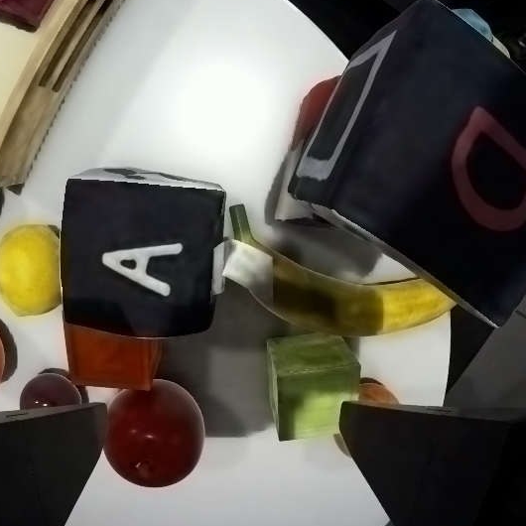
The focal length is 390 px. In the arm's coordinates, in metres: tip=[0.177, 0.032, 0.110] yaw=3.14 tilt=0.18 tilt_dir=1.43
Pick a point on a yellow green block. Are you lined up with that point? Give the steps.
Yellow green block: pixel (304, 387)
Spot straight below the gripper: (222, 278)
Offset right in the picture ≈ 0.052 m
Offset up in the picture ≈ -0.055 m
Picture right, in the arm's axes = (cos(yaw), sin(yaw)) = (cos(3.14), sin(3.14)) = (-1.000, 0.002)
Picture up, in the arm's axes = (-sin(yaw), cos(yaw)) = (-0.002, -1.000)
Move = offset right × picture right + offset up × picture up = 0.052 × (-1.000, 0.002) + (-0.055) × (-0.002, -1.000) = (-0.052, 0.055) m
Goal = tip + move = (0.177, 0.032) + (-0.052, 0.055) = (0.125, 0.087) m
Distance to move = √((-0.052)² + 0.055²) = 0.076 m
Lined up (within 0.02 m)? 0.076 ≥ 0.02, so no
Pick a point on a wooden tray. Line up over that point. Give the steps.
Wooden tray: pixel (7, 117)
Spot straight below the gripper: (222, 278)
Offset right in the picture ≈ -0.120 m
Offset up in the picture ≈ 0.114 m
Picture right, in the arm's axes = (cos(yaw), sin(yaw)) = (cos(3.14), sin(3.14)) = (-1.000, 0.002)
Picture up, in the arm's axes = (-sin(yaw), cos(yaw)) = (-0.002, -1.000)
Move = offset right × picture right + offset up × picture up = -0.120 × (-1.000, 0.002) + 0.114 × (-0.002, -1.000) = (0.120, -0.114) m
Goal = tip + move = (0.177, 0.032) + (0.120, -0.114) = (0.297, -0.082) m
Distance to move = √(0.120² + (-0.114)²) = 0.166 m
Already lined up (within 0.02 m)? 0.166 ≥ 0.02, so no
